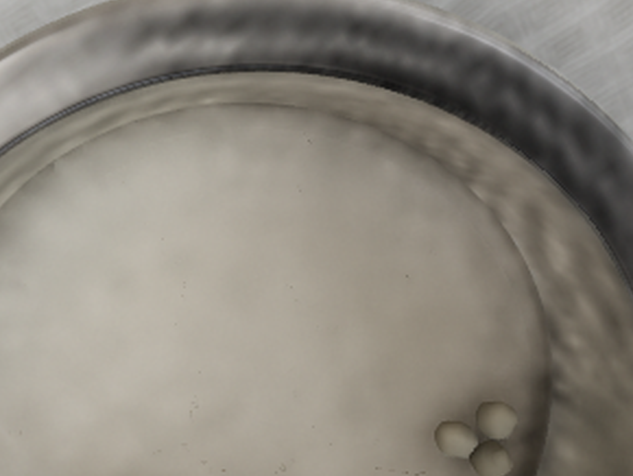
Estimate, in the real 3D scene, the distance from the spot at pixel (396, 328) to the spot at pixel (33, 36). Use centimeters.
Around 7.0 cm, point to point.
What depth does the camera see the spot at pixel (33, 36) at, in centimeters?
It's roughly 6.3 cm from the lens.
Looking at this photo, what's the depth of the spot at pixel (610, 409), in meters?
The camera is 0.098 m from the spot at pixel (610, 409).
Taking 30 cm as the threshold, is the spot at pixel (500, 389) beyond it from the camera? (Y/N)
N
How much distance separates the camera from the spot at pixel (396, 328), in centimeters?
Close to 9.8 cm.
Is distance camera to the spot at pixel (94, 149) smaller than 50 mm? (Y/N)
N
